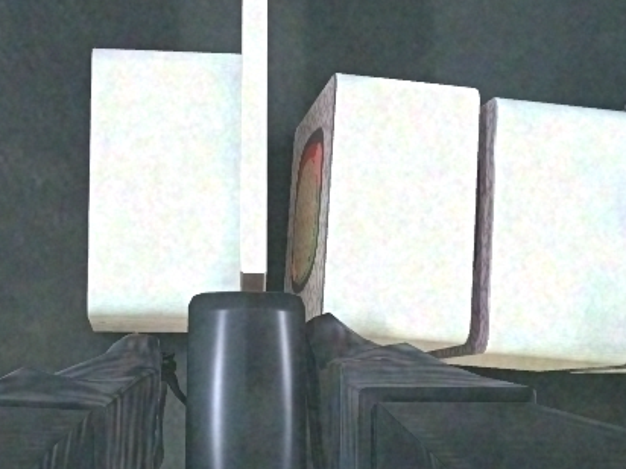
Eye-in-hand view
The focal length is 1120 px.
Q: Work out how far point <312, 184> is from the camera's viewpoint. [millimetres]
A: approximately 168 mm
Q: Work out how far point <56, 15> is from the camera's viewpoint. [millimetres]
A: approximately 191 mm
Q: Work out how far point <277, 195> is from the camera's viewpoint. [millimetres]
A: approximately 192 mm
